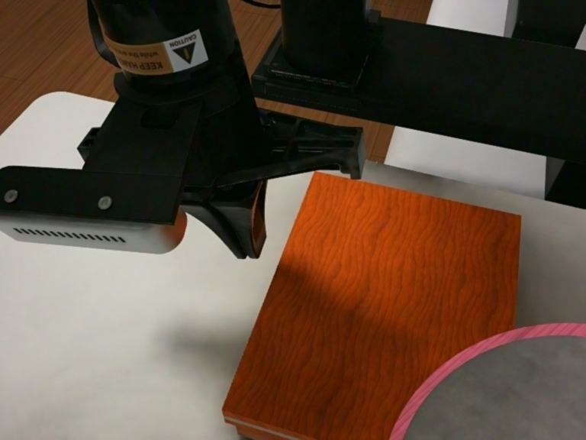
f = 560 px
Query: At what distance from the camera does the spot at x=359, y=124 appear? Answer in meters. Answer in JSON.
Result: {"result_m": 1.666}
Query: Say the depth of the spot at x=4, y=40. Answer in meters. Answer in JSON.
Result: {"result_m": 1.945}
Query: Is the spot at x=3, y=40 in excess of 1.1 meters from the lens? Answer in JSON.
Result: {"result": true}
